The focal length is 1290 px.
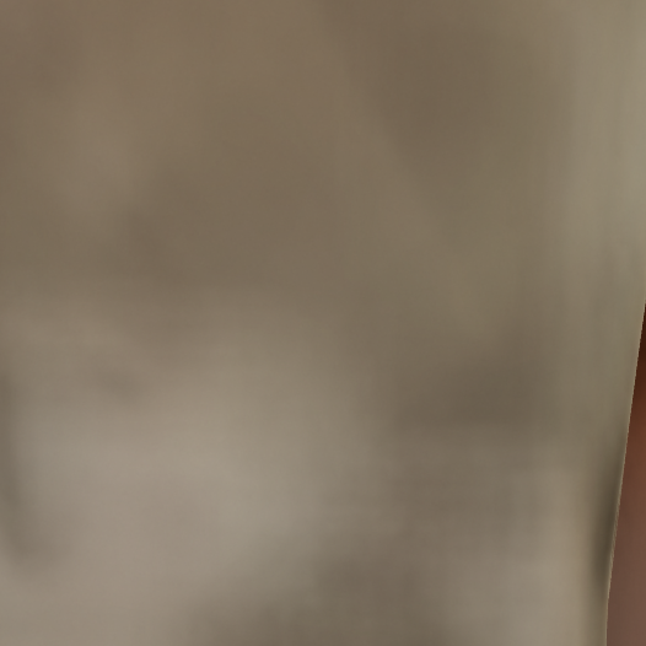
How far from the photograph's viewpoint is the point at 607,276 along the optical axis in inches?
7.17

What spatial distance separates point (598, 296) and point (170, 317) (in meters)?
0.062

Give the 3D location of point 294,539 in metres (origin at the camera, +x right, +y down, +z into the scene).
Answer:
(-0.004, 0.033, 0.195)

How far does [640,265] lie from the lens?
184mm

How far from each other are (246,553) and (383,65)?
0.076 meters

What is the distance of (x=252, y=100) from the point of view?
18.1 cm

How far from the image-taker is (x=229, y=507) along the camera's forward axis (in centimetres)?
19.5

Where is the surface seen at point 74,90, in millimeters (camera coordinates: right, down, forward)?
(-35, -33, 184)

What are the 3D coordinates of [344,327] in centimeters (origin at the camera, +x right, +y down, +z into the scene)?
(0.3, 0.1, 18.7)

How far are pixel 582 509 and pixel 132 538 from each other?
0.224 feet

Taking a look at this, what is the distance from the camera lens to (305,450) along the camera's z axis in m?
0.192

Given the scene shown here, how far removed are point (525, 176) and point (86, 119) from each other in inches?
2.46

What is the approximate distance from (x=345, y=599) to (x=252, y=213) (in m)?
0.061

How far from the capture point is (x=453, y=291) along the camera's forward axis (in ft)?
0.604

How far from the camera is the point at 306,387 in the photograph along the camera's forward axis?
189 mm

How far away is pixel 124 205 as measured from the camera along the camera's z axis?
0.186 metres

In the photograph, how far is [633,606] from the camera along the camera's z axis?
9.12 inches
